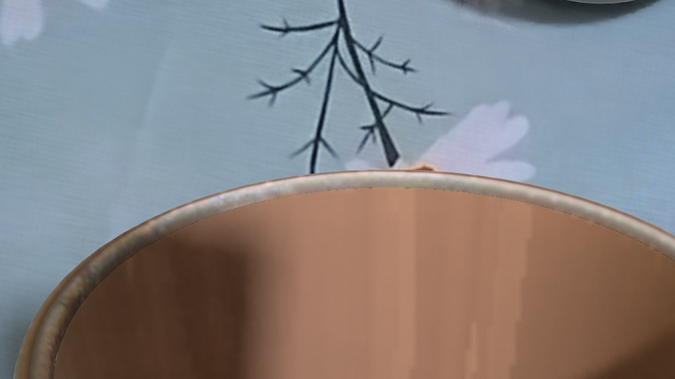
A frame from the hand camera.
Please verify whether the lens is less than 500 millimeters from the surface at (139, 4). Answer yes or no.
Yes.
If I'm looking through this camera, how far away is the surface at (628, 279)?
Approx. 108 millimeters.
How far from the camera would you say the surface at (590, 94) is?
Approx. 254 millimeters.
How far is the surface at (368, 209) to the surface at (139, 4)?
Approx. 164 millimeters.
